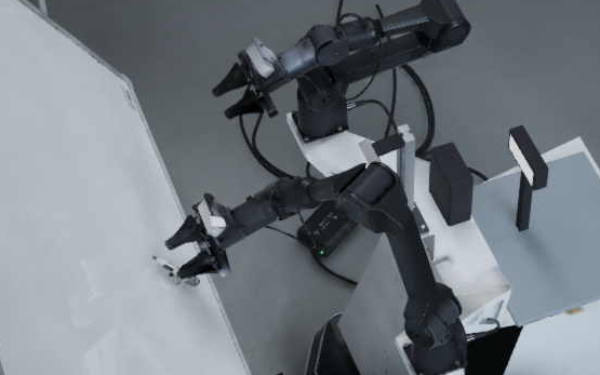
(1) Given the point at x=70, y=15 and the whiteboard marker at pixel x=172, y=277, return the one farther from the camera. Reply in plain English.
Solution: Checking the point at x=70, y=15 against the whiteboard marker at pixel x=172, y=277, the farther from the camera turns out to be the point at x=70, y=15.
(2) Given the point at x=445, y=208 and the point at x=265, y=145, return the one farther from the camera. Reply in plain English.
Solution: Checking the point at x=445, y=208 against the point at x=265, y=145, the farther from the camera turns out to be the point at x=265, y=145.
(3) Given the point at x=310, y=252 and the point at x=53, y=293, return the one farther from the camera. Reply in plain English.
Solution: Checking the point at x=310, y=252 against the point at x=53, y=293, the farther from the camera turns out to be the point at x=310, y=252.
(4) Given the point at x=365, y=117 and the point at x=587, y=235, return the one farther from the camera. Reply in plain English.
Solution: Checking the point at x=365, y=117 against the point at x=587, y=235, the farther from the camera turns out to be the point at x=365, y=117.
